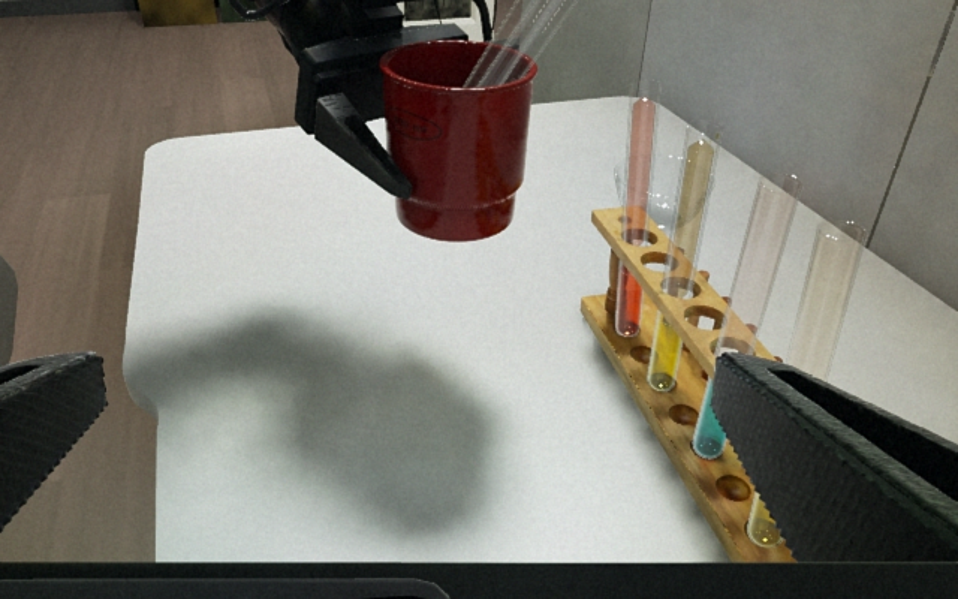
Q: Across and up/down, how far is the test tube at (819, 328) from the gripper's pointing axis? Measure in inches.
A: Right: 5.8 inches; down: 2.1 inches.
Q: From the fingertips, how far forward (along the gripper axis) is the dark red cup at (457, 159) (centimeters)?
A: 27.2 centimeters.
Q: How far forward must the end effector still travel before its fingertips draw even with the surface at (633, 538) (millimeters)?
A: 228 millimeters.
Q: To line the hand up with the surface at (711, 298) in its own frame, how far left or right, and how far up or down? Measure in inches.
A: Right: 5.5 inches; down: 3.0 inches.
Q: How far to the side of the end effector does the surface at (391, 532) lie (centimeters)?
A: Left: 3.5 centimeters.
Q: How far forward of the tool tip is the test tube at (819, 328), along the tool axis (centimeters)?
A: 17.5 centimeters.
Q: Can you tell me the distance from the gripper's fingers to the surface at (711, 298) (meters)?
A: 0.335 meters.
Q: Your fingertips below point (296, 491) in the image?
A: No.
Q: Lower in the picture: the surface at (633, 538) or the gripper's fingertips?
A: The surface at (633, 538).
